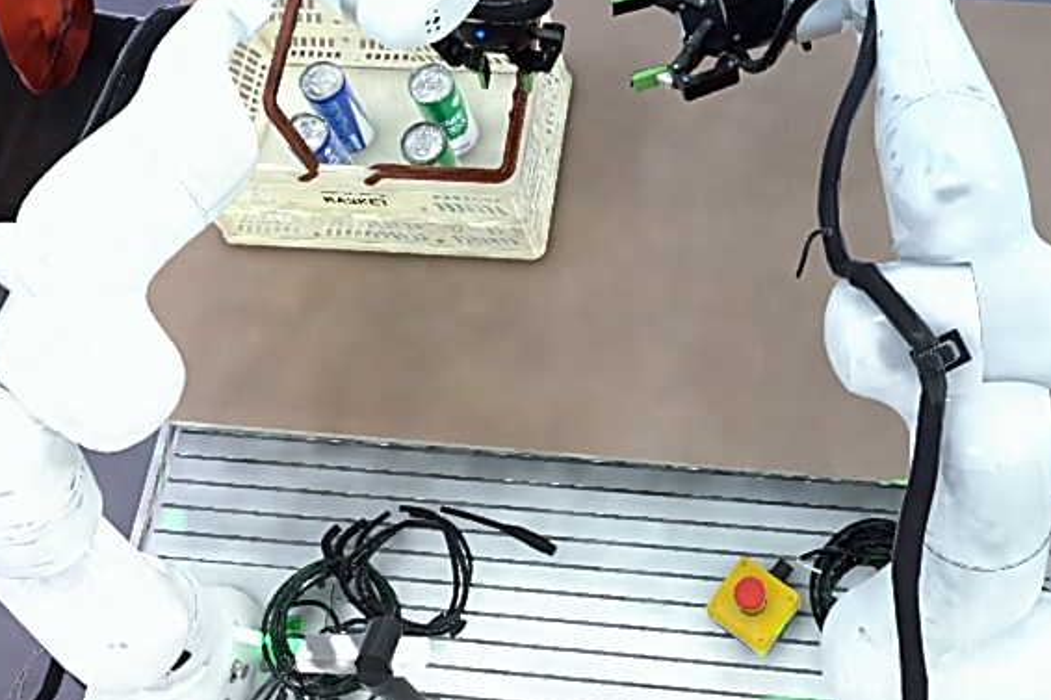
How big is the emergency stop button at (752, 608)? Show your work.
Actual span ≈ 10.0 cm
Edges: (732, 636), (785, 562)
Span in the image = √((785 - 732)² + (636 - 562)²) = 91 px
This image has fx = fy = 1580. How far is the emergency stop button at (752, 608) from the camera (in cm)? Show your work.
Distance from the camera = focal length · actual span / span in the image = 1580 · 10.0 / 91 = 173.6 cm
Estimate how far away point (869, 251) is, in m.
1.78
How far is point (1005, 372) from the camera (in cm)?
117.7
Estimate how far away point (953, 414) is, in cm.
117.0
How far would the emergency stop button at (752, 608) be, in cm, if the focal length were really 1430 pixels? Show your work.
Distance from the camera = focal length · actual span / span in the image = 1430 · 10.0 / 91 = 157.1 cm
